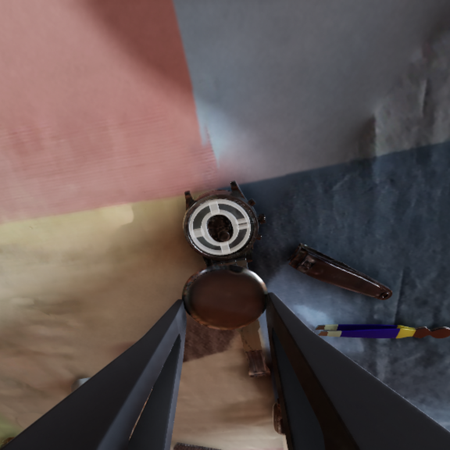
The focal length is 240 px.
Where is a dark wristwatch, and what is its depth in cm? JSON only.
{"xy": [208, 258], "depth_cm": 15.2}
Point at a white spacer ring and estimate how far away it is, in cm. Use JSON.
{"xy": [231, 216], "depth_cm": 13.6}
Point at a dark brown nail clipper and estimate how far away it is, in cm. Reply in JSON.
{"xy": [316, 267], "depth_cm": 14.8}
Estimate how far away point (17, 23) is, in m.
0.107
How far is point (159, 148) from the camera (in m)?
0.130
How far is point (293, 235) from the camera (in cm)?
15.2
